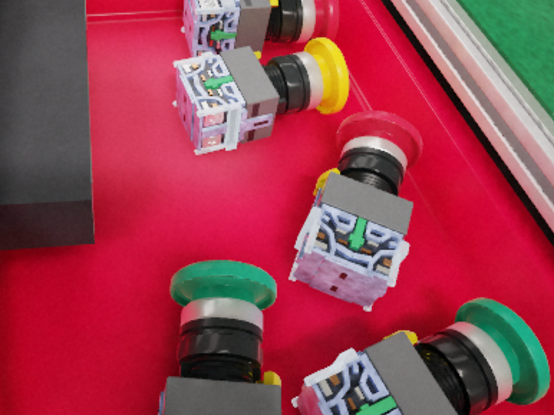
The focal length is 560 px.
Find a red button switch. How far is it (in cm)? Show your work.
Pixel: (353, 223)
Opposite edges: (334, 296), (397, 116)
Size in the image = sqrt((397 - 334)^2 + (296 - 116)^2) = 191 px
True size ≈ 8.3 cm
Depth = focal length * true size / size in the image = 560 * 8.3 / 191 = 24.3 cm
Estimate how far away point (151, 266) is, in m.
0.231
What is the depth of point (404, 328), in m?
0.230
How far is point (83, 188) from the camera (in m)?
0.183
